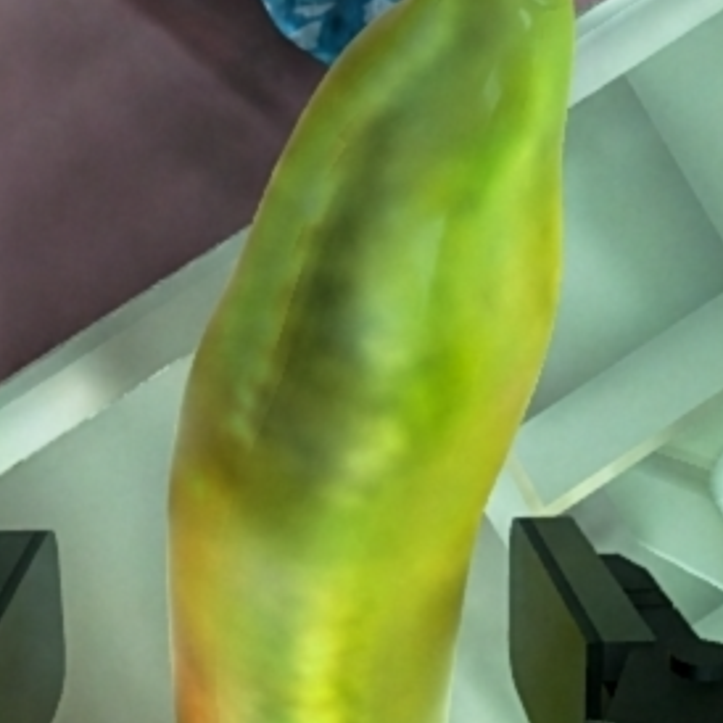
- more distant of the point at <236, 639> / the yellow banana at <349, 452>: point at <236, 639>
- the point at <705, 11> z-depth (cm): 14.6
- the point at <616, 251> depth estimate (cm): 20.3
- lens-to-point at <708, 526> distance (cm): 16.4
- distance camera to the point at <130, 402> (cm): 19.1
- distance between the point at <291, 539> and the yellow banana at <349, 452> (cm): 1.5
- the point at <291, 539> camera range (cm): 12.4
- sensor-to-point at <62, 354> distance (cm): 13.7
